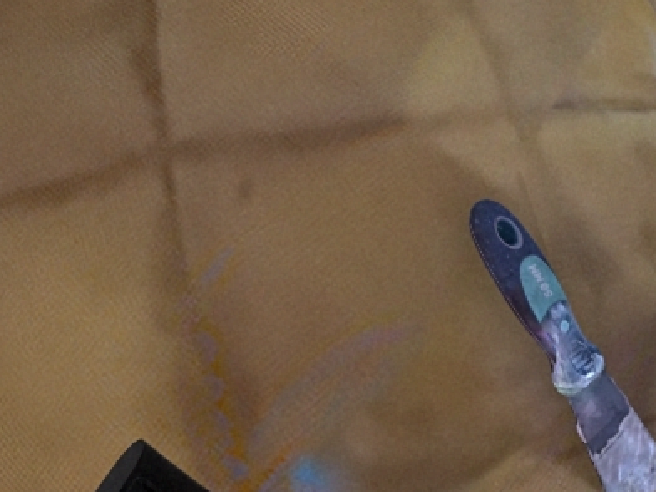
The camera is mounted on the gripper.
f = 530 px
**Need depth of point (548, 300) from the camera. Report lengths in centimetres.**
25.2

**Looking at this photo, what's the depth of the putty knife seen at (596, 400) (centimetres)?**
25.5

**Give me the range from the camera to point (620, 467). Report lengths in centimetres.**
24.7

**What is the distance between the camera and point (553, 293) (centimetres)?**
25.3

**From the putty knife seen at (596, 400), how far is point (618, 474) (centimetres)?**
4.6

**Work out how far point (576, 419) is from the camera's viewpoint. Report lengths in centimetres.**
25.0

